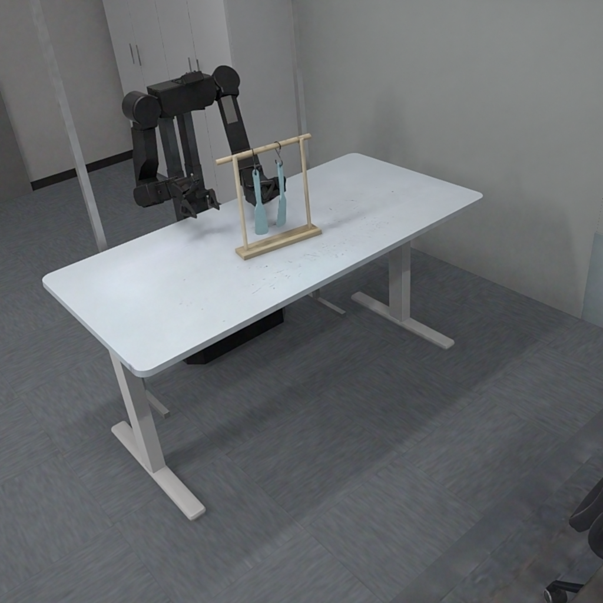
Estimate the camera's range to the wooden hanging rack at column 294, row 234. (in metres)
2.52 metres

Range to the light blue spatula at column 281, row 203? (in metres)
2.45 metres

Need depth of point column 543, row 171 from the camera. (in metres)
3.07 metres

